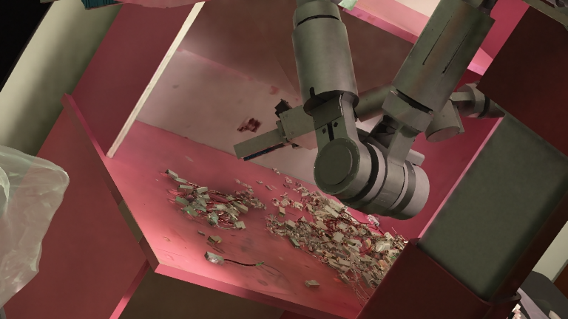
<question>Say how far point (177,311) is from the connector at (216,261). Answer in feet.</question>
<answer>2.0</answer>
<question>Estimate the distance that separates point (185,185) and point (555,291). Answer in feet.</question>
<answer>3.4</answer>
<question>From the camera, how far is the connector at (216,261), in feet?</question>
<answer>6.4</answer>
<question>camera to point (183,287) distance pls
Answer in feet.</question>
<answer>8.3</answer>
